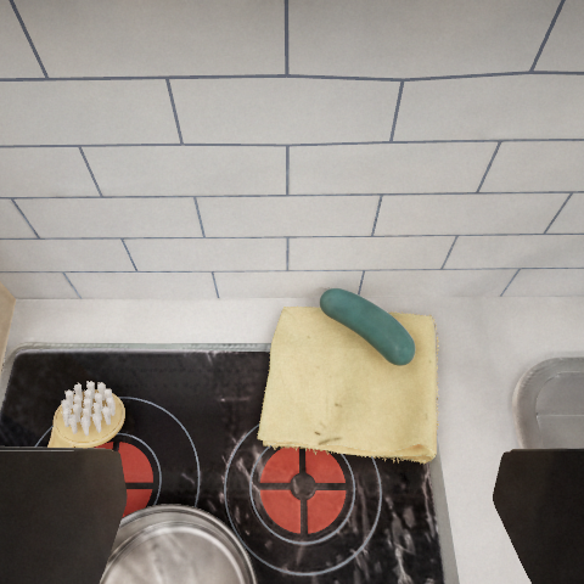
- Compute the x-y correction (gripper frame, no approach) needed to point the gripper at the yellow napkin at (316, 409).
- It's 0.018 metres right and 0.135 metres down in the gripper's frame.
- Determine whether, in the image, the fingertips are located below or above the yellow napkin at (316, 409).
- In the image, the fingertips are below the yellow napkin at (316, 409).
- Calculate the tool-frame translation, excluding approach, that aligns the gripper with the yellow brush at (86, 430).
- To center the yellow brush at (86, 430) on the tool axis, the gripper moves 0.116 metres left and 0.132 metres down.
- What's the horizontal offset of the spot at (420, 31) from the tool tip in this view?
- Looks like 0.048 metres right.
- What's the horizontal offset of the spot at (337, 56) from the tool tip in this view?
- Looks like 0.018 metres right.
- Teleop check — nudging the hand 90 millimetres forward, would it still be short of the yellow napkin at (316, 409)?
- Yes
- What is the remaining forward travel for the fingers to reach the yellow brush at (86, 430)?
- Around 0.170 metres forward.
